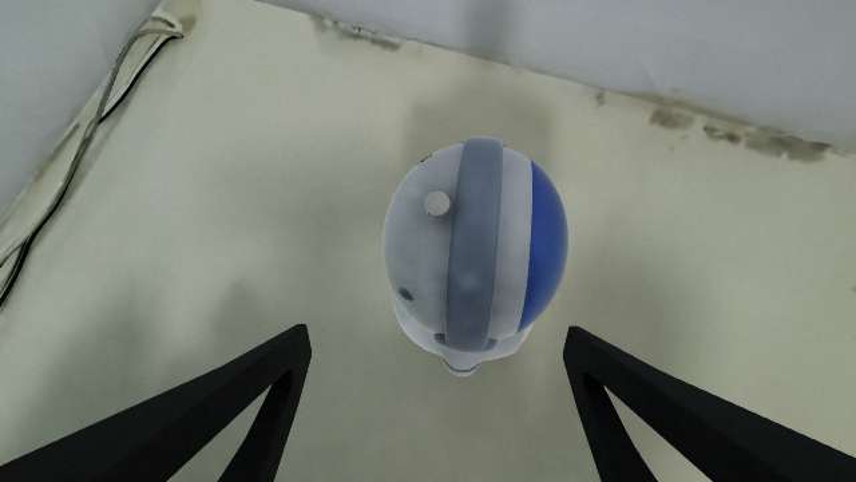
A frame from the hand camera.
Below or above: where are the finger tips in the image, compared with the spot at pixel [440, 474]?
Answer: above
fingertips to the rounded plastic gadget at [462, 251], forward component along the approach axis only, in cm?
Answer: 1.7 cm
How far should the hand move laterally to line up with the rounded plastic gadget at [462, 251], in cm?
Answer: 0.9 cm to the right
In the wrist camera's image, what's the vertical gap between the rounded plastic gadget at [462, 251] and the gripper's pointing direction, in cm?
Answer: 2.6 cm up
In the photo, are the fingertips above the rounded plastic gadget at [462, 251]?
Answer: no
